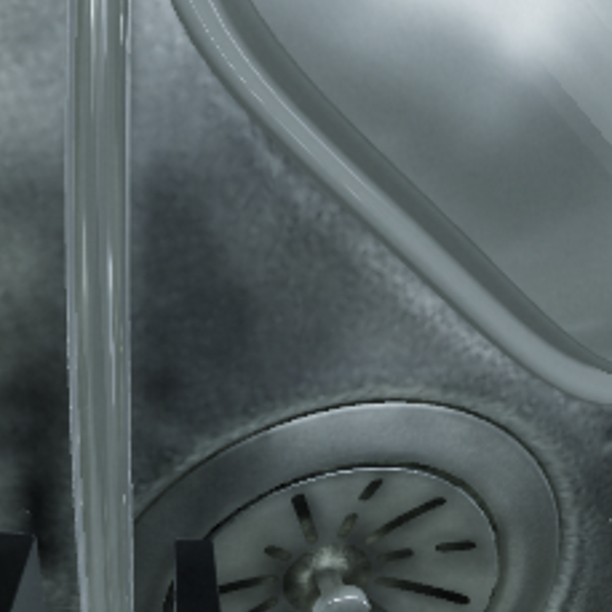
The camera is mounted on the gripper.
Seen from the camera, the point at (156, 348) lies at a depth of 0.111m.
The z-distance from the camera to the point at (231, 129) is 0.106m.
The z-distance from the camera to the point at (28, 575) is 0.097m.
Between the point at (134, 284) and the point at (527, 578), the nearer to the camera turns out to be the point at (134, 284).
By my estimate, the point at (212, 167) is 0.106m from the camera.
Measured from the camera, the point at (228, 271) is 0.111m away.
